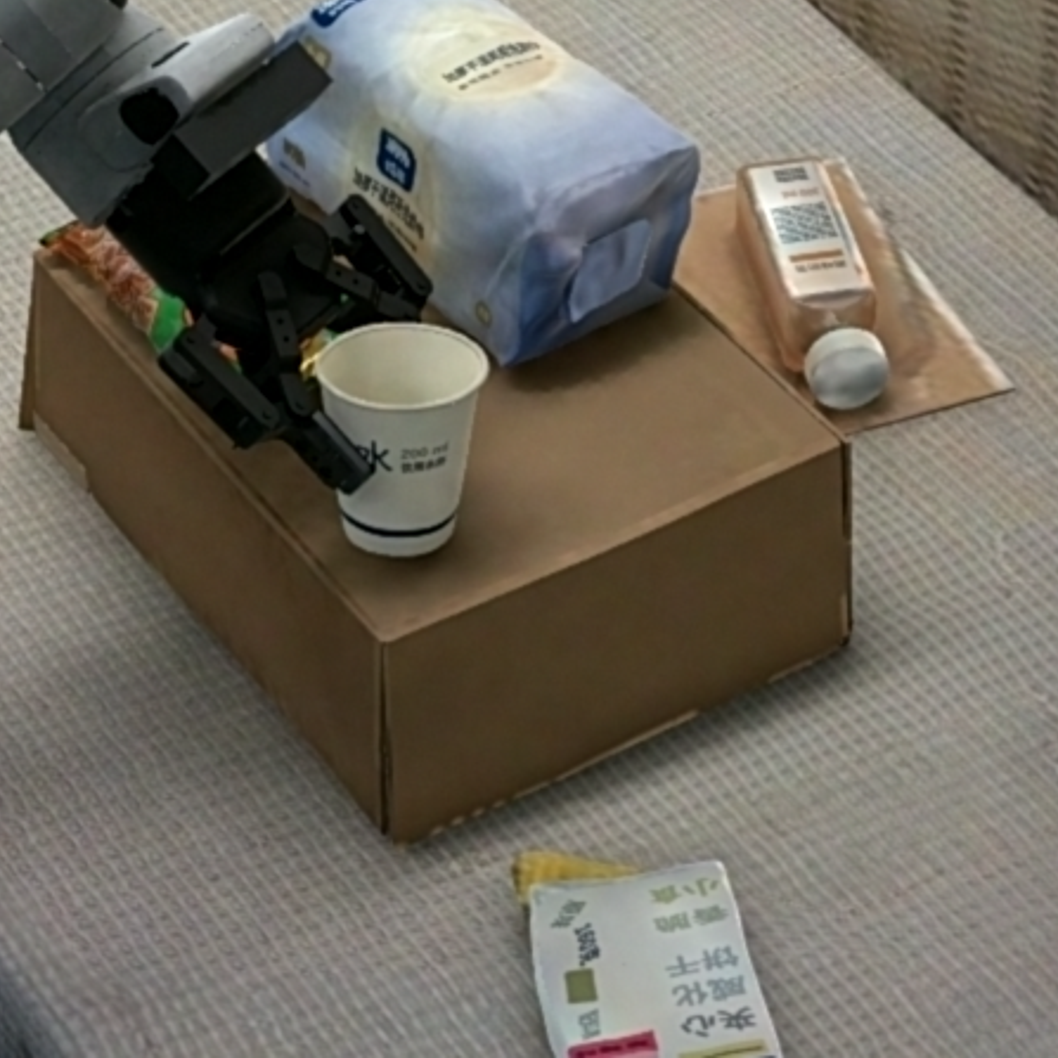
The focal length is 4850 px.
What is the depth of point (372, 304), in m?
2.210
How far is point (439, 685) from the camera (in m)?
2.196
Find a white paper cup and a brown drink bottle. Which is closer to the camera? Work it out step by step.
White paper cup: pixel (370, 375), depth ≈ 221.3 cm
Brown drink bottle: pixel (813, 252), depth ≈ 250.4 cm
Comparison: 221.3 < 250.4
Closer: white paper cup
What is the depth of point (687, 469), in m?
2.257
